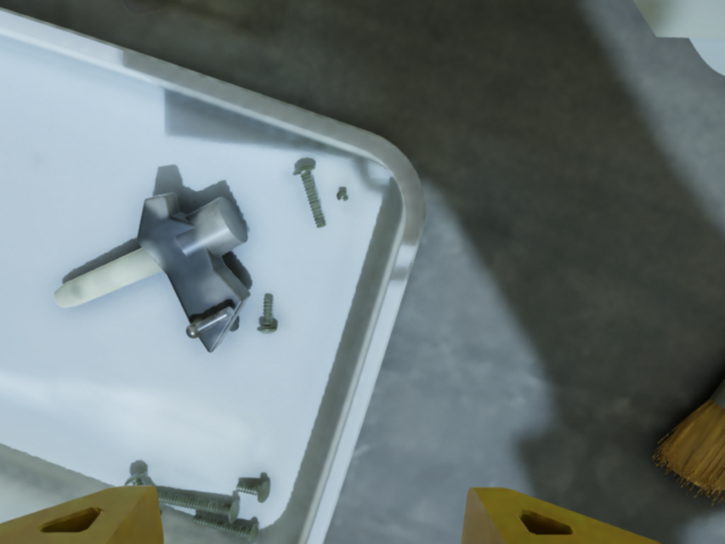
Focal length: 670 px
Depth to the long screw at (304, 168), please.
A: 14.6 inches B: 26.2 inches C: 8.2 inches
C
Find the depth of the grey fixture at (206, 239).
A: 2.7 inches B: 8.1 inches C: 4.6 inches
B
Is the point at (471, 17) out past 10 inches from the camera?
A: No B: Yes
A
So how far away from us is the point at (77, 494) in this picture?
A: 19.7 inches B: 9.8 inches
B
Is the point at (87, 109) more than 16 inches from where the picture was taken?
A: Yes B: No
B
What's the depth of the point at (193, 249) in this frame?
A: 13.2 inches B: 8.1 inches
B
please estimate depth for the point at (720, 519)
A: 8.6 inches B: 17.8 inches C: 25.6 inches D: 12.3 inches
A
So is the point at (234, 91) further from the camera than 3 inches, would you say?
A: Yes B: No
A
